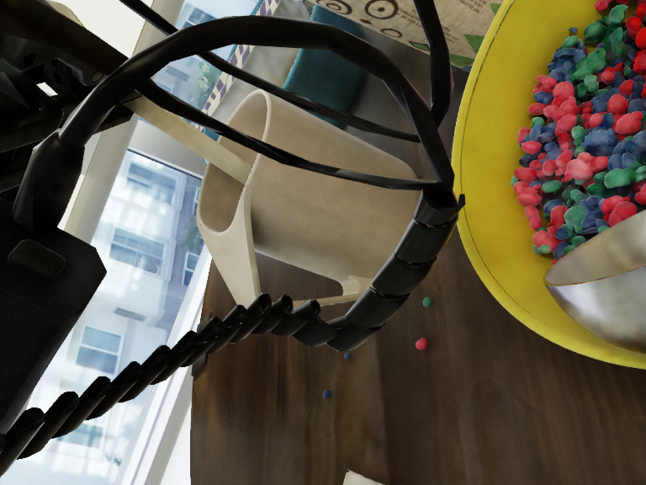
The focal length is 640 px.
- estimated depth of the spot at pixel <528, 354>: 10 in
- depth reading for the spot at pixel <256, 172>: 12 in
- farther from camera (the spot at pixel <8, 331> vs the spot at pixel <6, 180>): The spot at pixel <6, 180>
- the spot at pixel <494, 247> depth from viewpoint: 8 in
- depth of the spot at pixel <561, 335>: 6 in
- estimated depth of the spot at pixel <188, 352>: 7 in
